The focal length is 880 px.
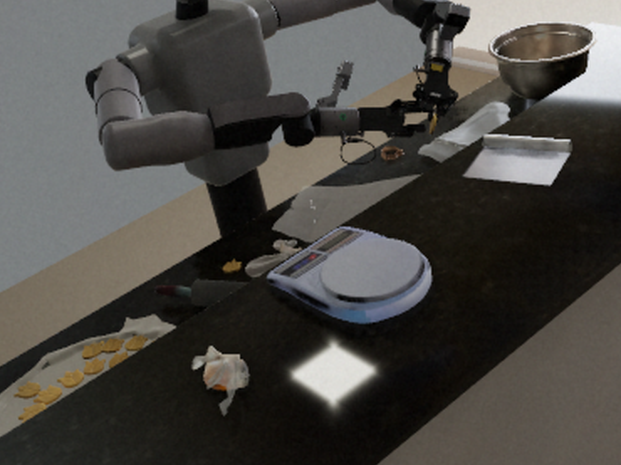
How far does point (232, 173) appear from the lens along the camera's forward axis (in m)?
2.022

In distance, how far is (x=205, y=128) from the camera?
1.597m

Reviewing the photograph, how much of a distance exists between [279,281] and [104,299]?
2259 mm

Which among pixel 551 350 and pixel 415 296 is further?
pixel 551 350

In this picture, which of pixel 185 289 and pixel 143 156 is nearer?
pixel 143 156

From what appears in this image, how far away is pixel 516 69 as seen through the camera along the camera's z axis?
2100 millimetres

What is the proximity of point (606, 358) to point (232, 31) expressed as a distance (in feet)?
3.316

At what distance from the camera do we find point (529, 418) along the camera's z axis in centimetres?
152.2

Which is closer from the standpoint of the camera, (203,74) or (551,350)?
(551,350)

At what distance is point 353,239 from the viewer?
1.311 metres

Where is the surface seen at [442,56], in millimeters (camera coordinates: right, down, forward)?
(271, -363, 1807)

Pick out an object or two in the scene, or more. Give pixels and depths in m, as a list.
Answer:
- white kitchen scale [346, 269]: 1.221 m
- steel mixing bowl [537, 49]: 2.262 m

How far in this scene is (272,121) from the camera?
5.310 feet

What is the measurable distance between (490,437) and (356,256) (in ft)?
1.443

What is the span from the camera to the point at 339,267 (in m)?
1.228

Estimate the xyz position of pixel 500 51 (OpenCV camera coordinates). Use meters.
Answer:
(0.481, -0.458, 2.219)

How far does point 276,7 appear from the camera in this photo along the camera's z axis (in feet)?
6.561

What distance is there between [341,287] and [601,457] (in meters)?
0.873
